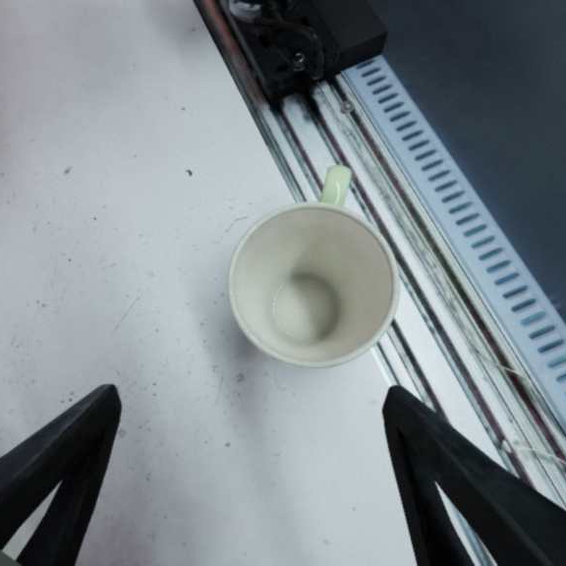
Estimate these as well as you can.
axial distance tip to the surface at (211, 78): 29 cm
axial distance tip to the surface at (251, 468): 5 cm
left/right shift for the surface at (211, 78): Left 5 cm
the surface at (259, 417) gripper-relative location: Right 0 cm; down 11 cm; forward 7 cm
the surface at (251, 468) alignment move from the gripper's centerline: Left 1 cm; down 14 cm
